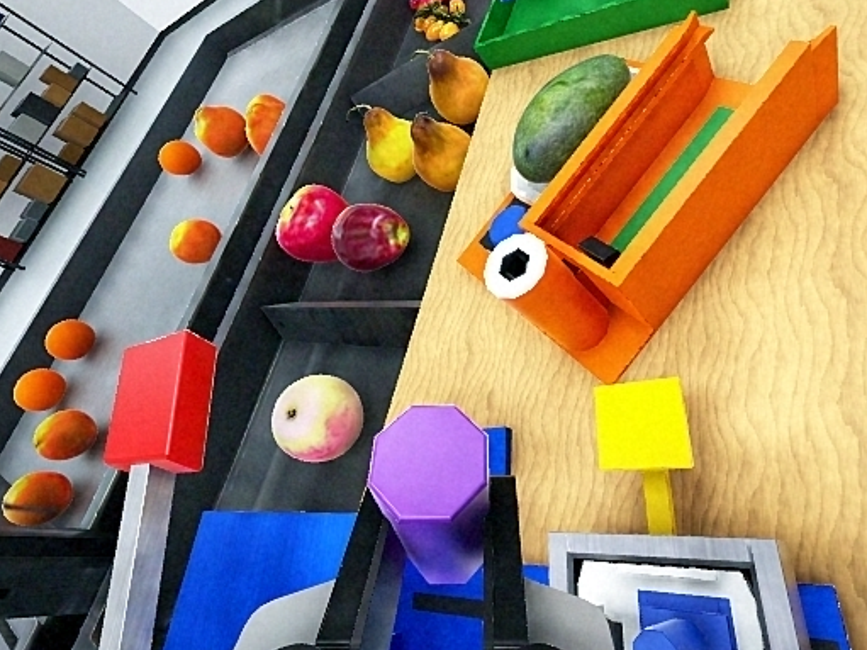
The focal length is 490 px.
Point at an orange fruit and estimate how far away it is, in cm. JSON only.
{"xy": [82, 431], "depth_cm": 76.2}
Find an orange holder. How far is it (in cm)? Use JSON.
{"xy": [660, 182], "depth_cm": 30.9}
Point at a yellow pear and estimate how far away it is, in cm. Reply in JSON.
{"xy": [399, 168], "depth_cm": 59.7}
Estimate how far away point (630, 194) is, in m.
0.318
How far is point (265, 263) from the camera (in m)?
0.612
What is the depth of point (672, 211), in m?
0.229
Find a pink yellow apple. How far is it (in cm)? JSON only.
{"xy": [306, 408], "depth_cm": 43.5}
